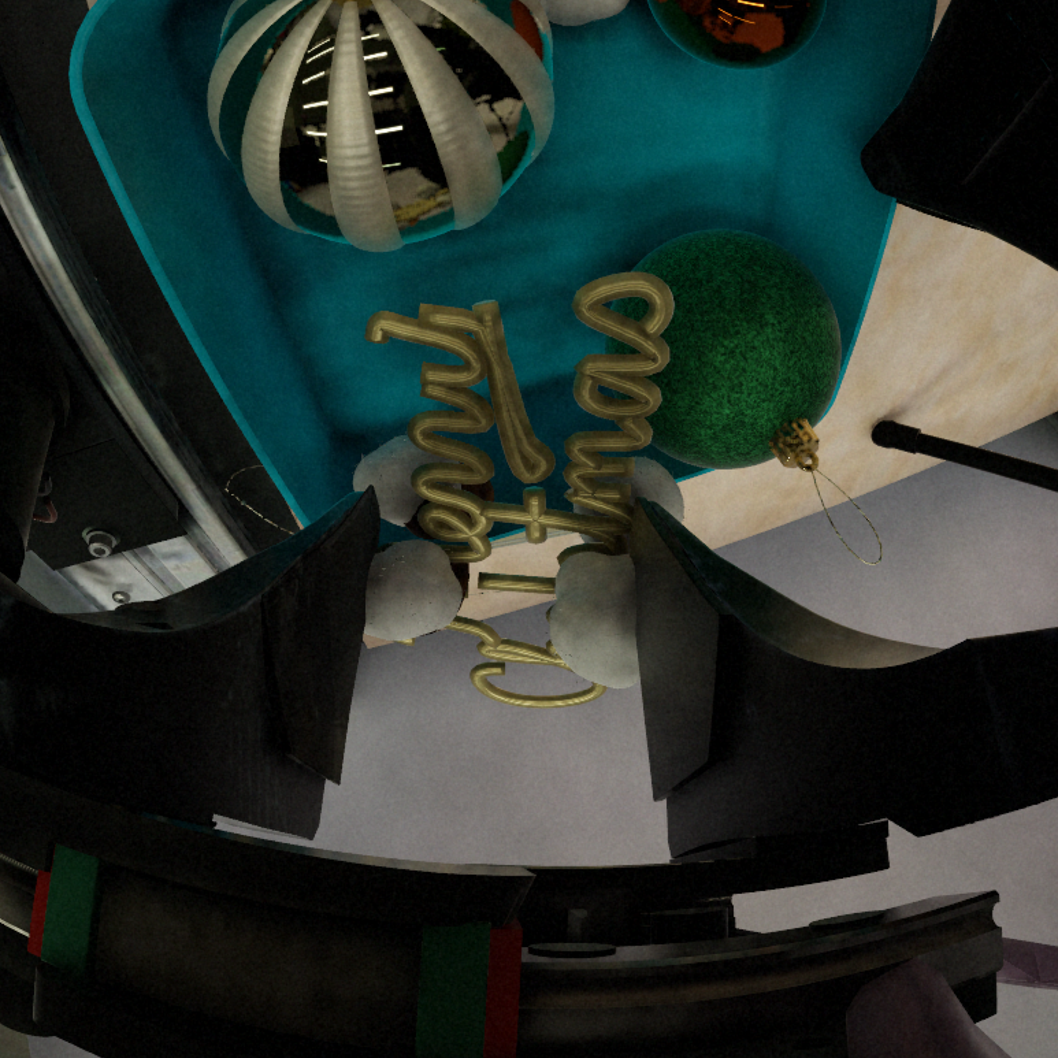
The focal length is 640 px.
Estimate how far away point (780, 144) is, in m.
0.178
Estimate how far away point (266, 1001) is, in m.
0.023
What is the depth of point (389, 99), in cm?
8.7
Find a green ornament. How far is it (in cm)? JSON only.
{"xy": [746, 292], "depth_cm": 15.8}
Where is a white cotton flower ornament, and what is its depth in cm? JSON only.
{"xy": [591, 643], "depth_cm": 13.6}
